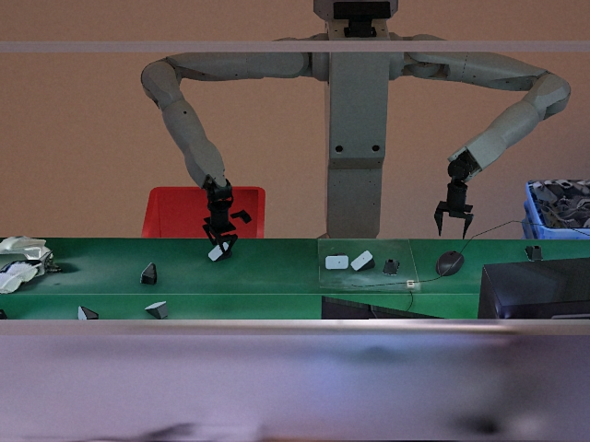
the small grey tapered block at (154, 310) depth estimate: 3.45 m
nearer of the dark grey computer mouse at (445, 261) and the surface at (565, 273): The surface at (565, 273)
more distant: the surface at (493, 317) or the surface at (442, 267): The surface at (442, 267)
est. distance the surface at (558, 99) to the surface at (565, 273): 0.87 m
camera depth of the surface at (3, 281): 3.58 m
